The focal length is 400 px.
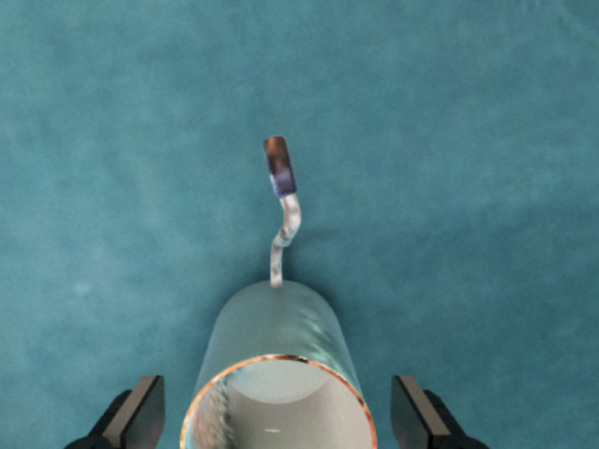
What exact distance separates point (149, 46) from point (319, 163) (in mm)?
100

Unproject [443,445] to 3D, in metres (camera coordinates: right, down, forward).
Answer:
(0.038, 0.059, 0.111)

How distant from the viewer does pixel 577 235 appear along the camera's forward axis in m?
0.21

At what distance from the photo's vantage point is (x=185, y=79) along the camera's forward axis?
0.19 meters

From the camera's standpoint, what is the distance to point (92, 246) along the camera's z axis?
199 millimetres

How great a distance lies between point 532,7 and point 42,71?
237mm

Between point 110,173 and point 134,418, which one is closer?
point 134,418

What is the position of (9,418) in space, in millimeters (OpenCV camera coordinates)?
(-153, 102, 208)

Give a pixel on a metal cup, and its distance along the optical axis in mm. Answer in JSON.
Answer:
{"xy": [266, 365], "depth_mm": 211}

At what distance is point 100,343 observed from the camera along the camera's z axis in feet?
0.68

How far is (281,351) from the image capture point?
131 millimetres

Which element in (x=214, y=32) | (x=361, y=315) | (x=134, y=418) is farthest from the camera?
(x=361, y=315)

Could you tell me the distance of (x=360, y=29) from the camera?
19.3cm

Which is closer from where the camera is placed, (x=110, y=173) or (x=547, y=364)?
(x=110, y=173)

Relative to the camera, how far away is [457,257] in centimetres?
21.0

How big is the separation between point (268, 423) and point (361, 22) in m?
0.20

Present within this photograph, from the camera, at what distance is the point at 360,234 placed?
0.675ft

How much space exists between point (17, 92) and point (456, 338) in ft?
0.83
